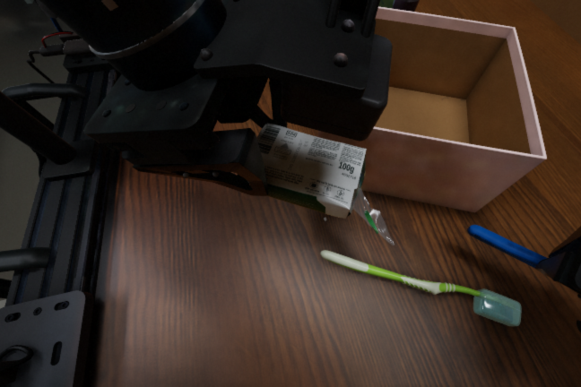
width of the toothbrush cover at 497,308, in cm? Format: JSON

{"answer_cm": 2.3}

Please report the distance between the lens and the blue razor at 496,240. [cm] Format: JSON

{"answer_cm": 23.2}

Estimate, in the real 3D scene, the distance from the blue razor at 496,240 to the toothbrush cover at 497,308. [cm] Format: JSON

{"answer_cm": 6.1}

